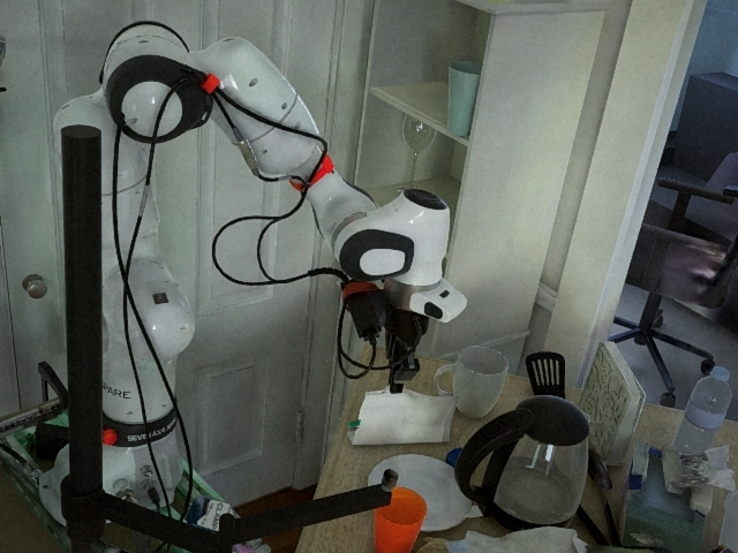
### Range to the glass electric kettle at 524,453?
1.28m

### Range to the office chair at 652,265?
3.07m

### Range to the white patterned napkin holder at 609,427?
1.49m

### Range to the surface at 437,375?
1.56m

### Range to the surface at 665,81?
1.61m

### Range to the black slotted spatula at 536,388?
1.66m

### Guess how far the surface at 336,310 is from the lens.
2.38m

### camera distance: the surface at 672,21 less than the surface at 315,459?
yes

